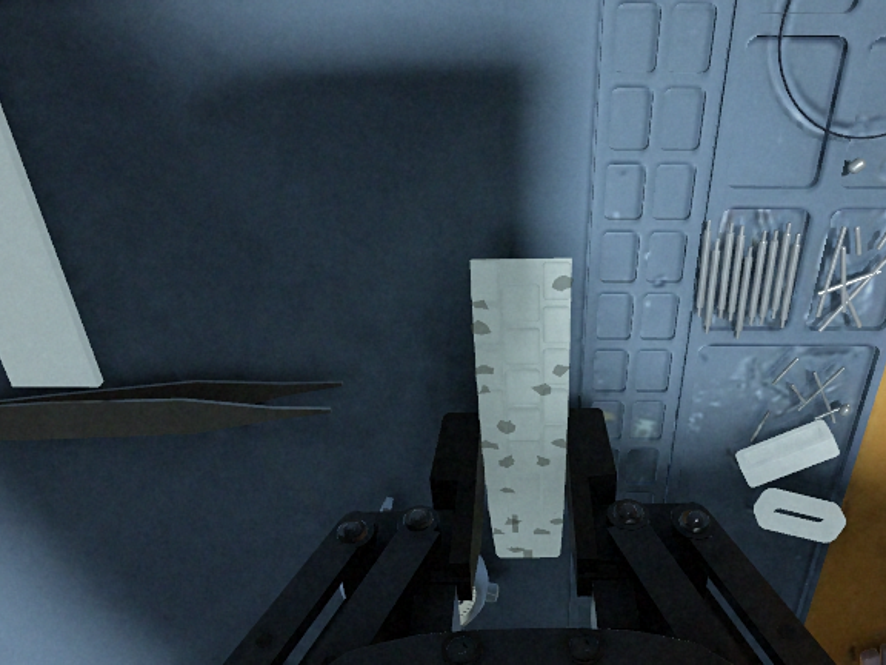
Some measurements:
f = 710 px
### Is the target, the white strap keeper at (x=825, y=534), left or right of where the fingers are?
right

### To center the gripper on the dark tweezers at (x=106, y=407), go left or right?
left

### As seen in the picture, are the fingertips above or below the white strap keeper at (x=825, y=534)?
above

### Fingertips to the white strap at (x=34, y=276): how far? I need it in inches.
3.8 inches

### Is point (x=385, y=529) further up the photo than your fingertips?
no

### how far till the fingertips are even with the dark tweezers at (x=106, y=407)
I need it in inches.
0.2 inches

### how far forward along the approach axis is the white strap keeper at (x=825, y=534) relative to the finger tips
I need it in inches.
0.3 inches

